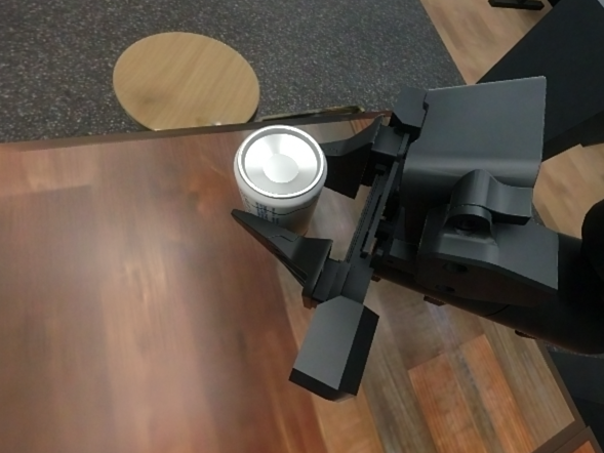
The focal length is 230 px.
How far is the spot at <121, 419> from where the picture was taken (cm)?
16.4
How far is the spot at <201, 410> from me, looking through this camera (cm)?
17.7
Compare the depth of the spot at <254, 333> and the spot at <544, 70>. Which is farther?
spot at <544, 70>
Tell me how far into the scene the spot at <73, 372> sits, measured from the camera. I need it in cm.
16.7
i need the depth for the spot at <459, 444>
I need it in cm.
21.4
The spot at <201, 410> to the spot at <544, 70>, how far (cm)?
54.9
